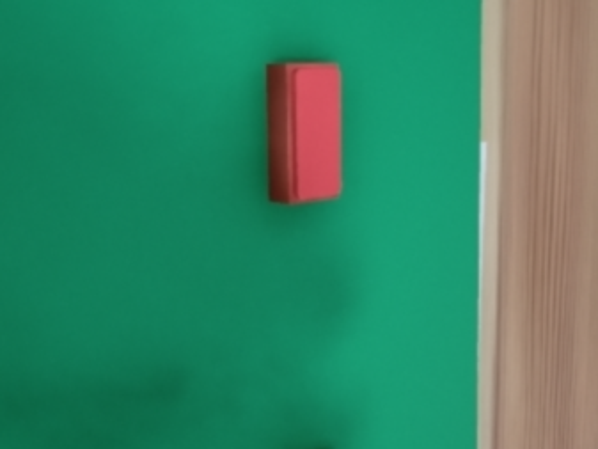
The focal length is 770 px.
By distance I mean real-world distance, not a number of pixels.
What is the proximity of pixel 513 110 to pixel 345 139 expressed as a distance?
89 millimetres

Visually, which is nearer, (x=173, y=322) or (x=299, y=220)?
(x=173, y=322)

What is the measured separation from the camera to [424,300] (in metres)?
0.23

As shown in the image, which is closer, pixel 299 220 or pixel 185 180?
pixel 185 180

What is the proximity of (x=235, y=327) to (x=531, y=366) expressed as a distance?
150 millimetres

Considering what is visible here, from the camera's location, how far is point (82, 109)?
0.15 m

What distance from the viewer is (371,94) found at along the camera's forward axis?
0.20 m

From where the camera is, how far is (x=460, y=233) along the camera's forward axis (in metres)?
0.23

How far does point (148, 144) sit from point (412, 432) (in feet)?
0.41

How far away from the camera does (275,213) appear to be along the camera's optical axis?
0.18m

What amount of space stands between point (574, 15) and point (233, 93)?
160 millimetres

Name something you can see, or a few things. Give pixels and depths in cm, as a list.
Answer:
- red toy brick (297,89): 17.2 cm

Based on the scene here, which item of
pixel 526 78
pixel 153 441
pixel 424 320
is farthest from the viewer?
pixel 526 78

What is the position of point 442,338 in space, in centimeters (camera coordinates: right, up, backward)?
(4.3, -3.4, -23.4)

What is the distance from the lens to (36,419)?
0.496ft

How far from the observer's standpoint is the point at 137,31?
0.15 meters

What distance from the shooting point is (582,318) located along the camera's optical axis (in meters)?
0.31

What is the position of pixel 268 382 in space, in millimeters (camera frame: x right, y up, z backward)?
(-7, -39, -190)
